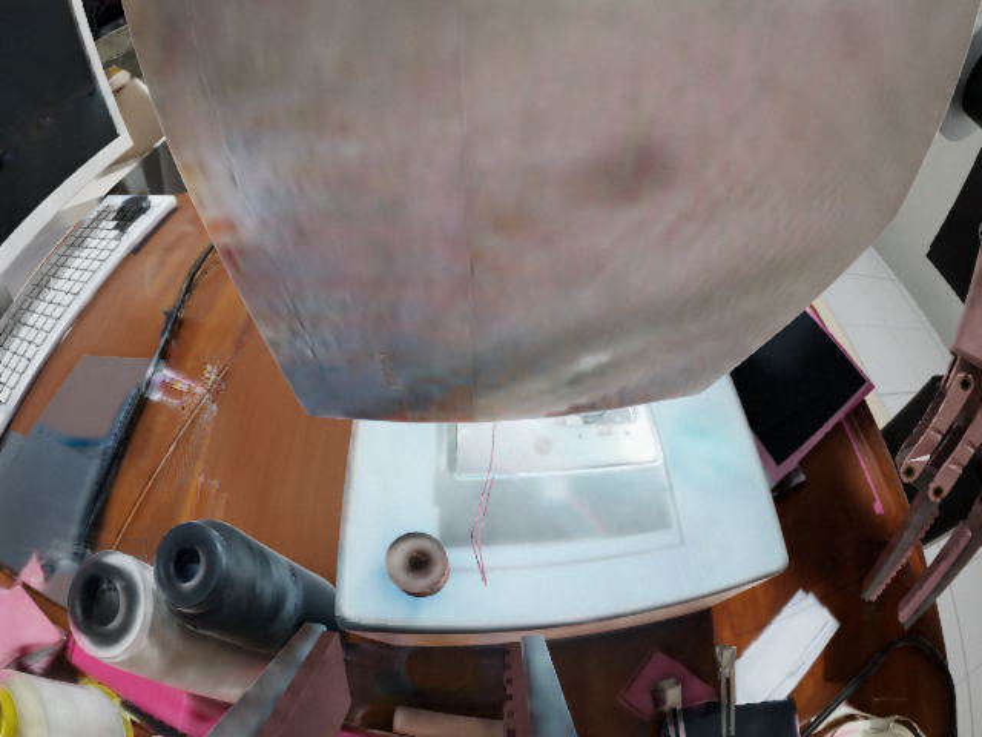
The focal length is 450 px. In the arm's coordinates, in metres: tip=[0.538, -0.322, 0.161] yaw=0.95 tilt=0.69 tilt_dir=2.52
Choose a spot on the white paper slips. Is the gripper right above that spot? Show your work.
White paper slips: pixel (767, 657)
Spot straight below the gripper: (463, 675)
Gap right in the picture ≈ 0.164 m
Gap up in the picture ≈ -0.011 m (measured parallel to the ground, though from here the point appears above the landing spot)
Picture right, in the arm's axes = (cos(yaw), sin(yaw)) = (cos(0.95), sin(0.95)) = (0.582, 0.813)
Picture up, in the arm's axes = (-sin(yaw), cos(yaw)) = (-0.813, 0.582)
Move = gap right * picture right + gap up * picture up = 0.164 * (0.582, 0.813) + (-0.011) * (-0.813, 0.582) = (0.104, 0.127) m
Target = tip + move = (0.538, -0.322) + (0.104, 0.127) = (0.642, -0.195) m
Length of the move = sqrt(0.104^2 + 0.127^2) = 0.164 m
Lined up (within 0.02 m)? 0.164 >= 0.02, so no
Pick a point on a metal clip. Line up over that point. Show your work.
Metal clip: pixel (724, 657)
Spot straight below the gripper: (463, 675)
Gap right in the picture ≈ 0.133 m
Gap up in the picture ≈ -0.005 m (measured parallel to the ground, though from here the point appears above the landing spot)
Picture right, in the arm's axes = (cos(yaw), sin(yaw)) = (cos(0.95), sin(0.95)) = (0.582, 0.813)
Picture up, in the arm's axes = (-sin(yaw), cos(yaw)) = (-0.813, 0.582)
Move = gap right * picture right + gap up * picture up = 0.133 * (0.582, 0.813) + (-0.005) * (-0.813, 0.582) = (0.081, 0.105) m
Target = tip + move = (0.538, -0.322) + (0.081, 0.105) = (0.619, -0.217) m
Length of the move = sqrt(0.081^2 + 0.105^2) = 0.133 m
Already lined up (within 0.02 m)? 0.133 >= 0.02, so no
